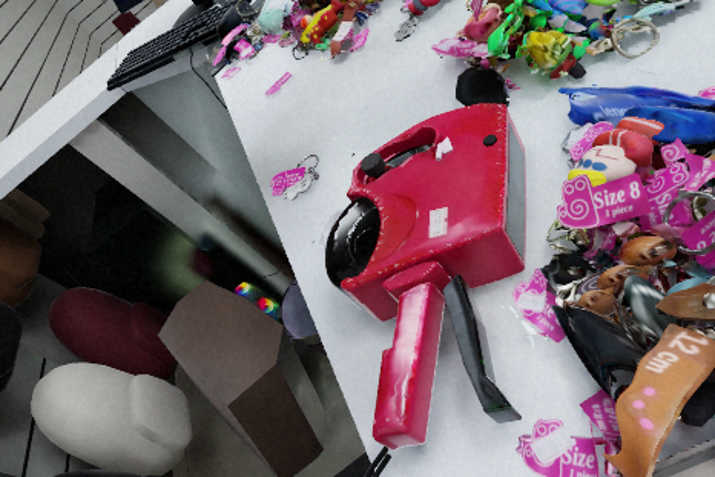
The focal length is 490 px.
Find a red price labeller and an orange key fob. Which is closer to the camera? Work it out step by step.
Red price labeller: at (445, 177), depth: about 32.7 cm
Orange key fob: at (669, 371), depth: about 20.4 cm
Depths: 20.4 < 32.7
Closer: orange key fob
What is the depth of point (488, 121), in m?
0.34
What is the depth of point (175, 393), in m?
1.65
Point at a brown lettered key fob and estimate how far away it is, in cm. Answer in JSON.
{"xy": [689, 305], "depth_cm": 20.8}
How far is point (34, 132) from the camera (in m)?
1.41
